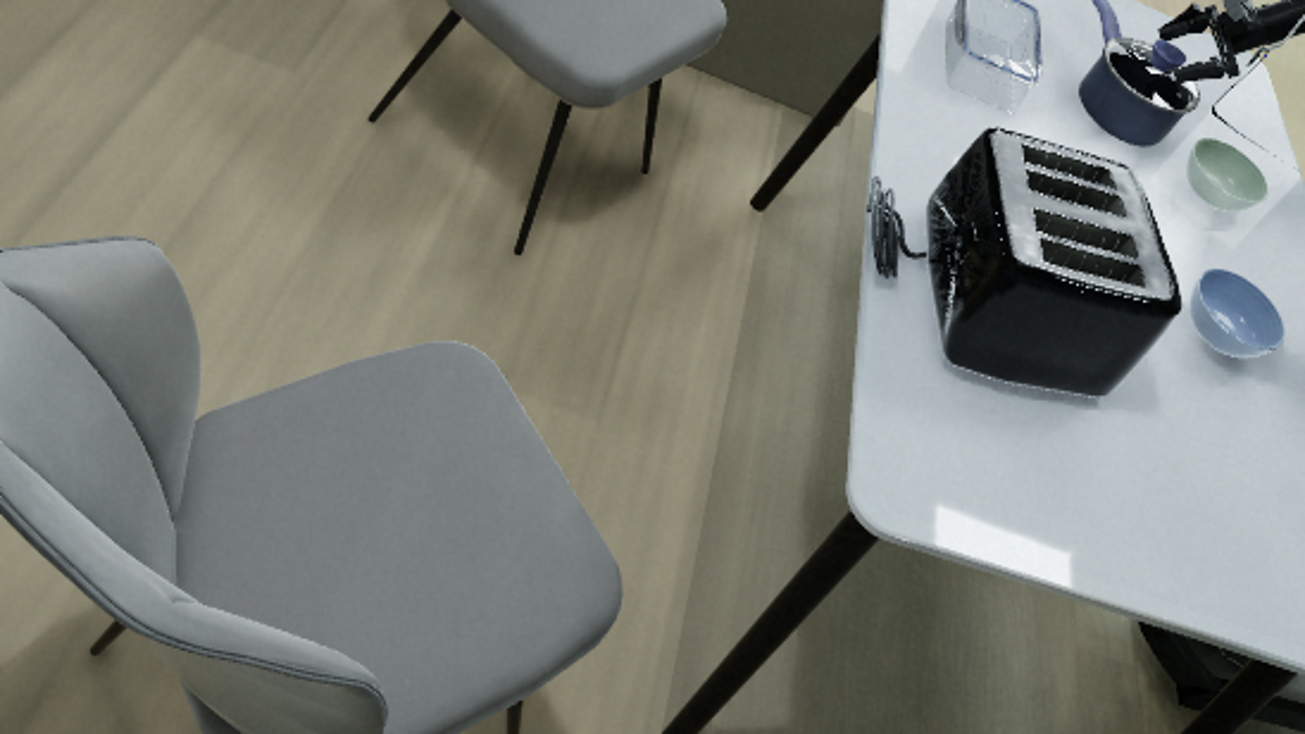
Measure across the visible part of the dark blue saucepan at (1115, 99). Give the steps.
Physical span ≈ 15.1 cm
Opposite edges: (1086, 74), (1161, 138)
Apparent span = sqrt((1161 - 1086)^2 + (138 - 74)^2) = 99 px
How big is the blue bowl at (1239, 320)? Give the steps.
Physical span ≈ 13.5 cm
Opposite edges: (1198, 280), (1269, 351)
Apparent span = sqrt((1269 - 1198)^2 + (351 - 280)^2) = 100 px
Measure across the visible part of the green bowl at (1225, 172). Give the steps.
Physical span ≈ 13.7 cm
Opposite edges: (1188, 153), (1261, 202)
Apparent span = sqrt((1261 - 1188)^2 + (202 - 153)^2) = 88 px
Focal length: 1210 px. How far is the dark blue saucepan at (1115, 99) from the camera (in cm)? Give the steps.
Depth = focal length * physical span / apparent span = 1210 * 15.1 / 99 = 184.6 cm
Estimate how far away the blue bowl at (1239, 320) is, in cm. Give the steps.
Depth = focal length * physical span / apparent span = 1210 * 13.5 / 100 = 163.3 cm
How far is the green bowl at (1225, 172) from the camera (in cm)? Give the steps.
Depth = focal length * physical span / apparent span = 1210 * 13.7 / 88 = 188.4 cm
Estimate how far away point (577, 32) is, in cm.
199.4
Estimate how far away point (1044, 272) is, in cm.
131.0
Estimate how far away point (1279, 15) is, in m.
1.766
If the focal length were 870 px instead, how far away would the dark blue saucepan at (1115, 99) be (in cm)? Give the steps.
Depth = focal length * physical span / apparent span = 870 * 15.1 / 99 = 132.7 cm
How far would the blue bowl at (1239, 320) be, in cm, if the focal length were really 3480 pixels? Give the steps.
Depth = focal length * physical span / apparent span = 3480 * 13.5 / 100 = 469.8 cm
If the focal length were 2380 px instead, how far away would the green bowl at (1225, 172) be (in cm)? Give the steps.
Depth = focal length * physical span / apparent span = 2380 * 13.7 / 88 = 370.5 cm
